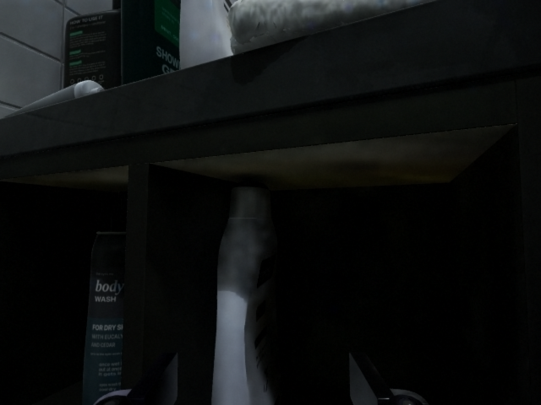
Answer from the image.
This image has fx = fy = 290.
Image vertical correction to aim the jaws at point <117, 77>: Up.
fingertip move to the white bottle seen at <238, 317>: Left 1.9cm, then up 0.3cm, then forward 5.8cm.
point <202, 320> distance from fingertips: 10.5cm.
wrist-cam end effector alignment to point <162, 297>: Left 7.0cm, then up 1.9cm.
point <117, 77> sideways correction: Left 16.0cm.
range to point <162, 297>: 20.2cm.
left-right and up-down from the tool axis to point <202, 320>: Left 5.2cm, then down 1.0cm.
